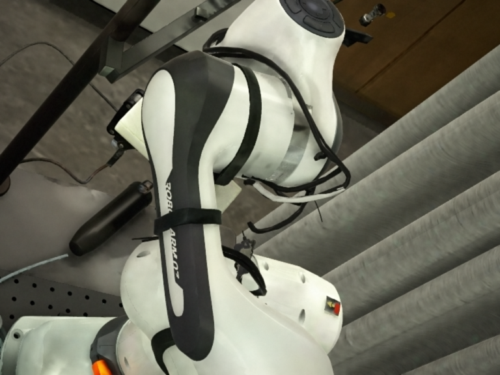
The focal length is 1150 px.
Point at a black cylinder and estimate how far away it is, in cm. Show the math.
Location: (81, 243)
Edge pixels: (103, 207), (121, 228)
Span in pixels = √((121 − 103)² + (228 − 207)²) = 28 px
Real span ≈ 3.9 cm
Distance from the camera = focal length × real span / span in pixels = 1150 × 3.9 / 28 = 160.2 cm
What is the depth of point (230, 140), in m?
0.970
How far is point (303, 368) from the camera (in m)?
0.935
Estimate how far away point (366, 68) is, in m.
3.040
